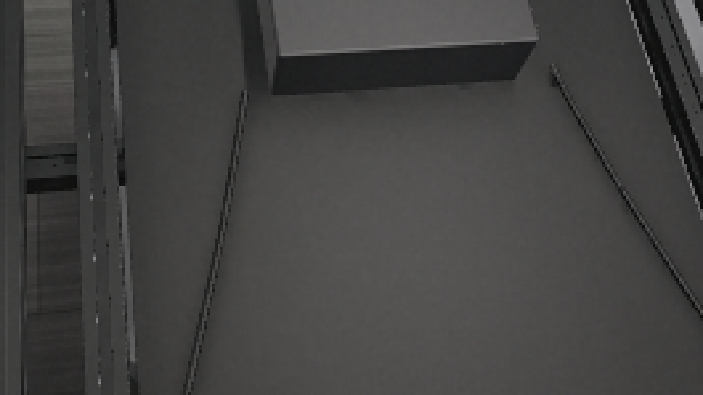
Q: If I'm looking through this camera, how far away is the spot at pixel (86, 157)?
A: Around 74.0 centimeters.
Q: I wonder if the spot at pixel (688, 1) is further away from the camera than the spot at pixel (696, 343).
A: yes
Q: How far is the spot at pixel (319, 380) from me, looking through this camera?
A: 72.7 centimeters.
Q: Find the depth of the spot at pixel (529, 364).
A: Estimated at 75.6 centimeters.
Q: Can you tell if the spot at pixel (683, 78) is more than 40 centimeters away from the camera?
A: yes
